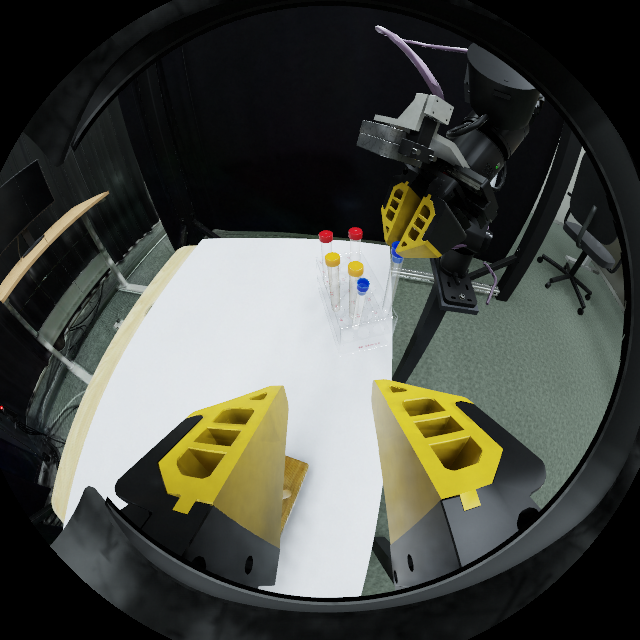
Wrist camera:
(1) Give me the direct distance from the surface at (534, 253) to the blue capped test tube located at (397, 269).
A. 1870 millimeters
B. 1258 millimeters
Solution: B. 1258 millimeters
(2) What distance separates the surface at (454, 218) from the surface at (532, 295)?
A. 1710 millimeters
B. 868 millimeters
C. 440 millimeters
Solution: A. 1710 millimeters
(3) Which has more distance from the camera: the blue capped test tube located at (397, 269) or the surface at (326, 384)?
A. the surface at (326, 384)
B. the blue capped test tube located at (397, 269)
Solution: A. the surface at (326, 384)
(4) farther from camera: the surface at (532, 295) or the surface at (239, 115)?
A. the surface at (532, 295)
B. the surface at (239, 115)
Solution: A. the surface at (532, 295)
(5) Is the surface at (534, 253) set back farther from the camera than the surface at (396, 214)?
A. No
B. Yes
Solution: B. Yes
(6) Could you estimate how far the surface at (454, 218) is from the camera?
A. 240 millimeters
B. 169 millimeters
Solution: B. 169 millimeters
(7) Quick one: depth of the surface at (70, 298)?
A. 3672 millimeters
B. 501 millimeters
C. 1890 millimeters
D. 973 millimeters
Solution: D. 973 millimeters
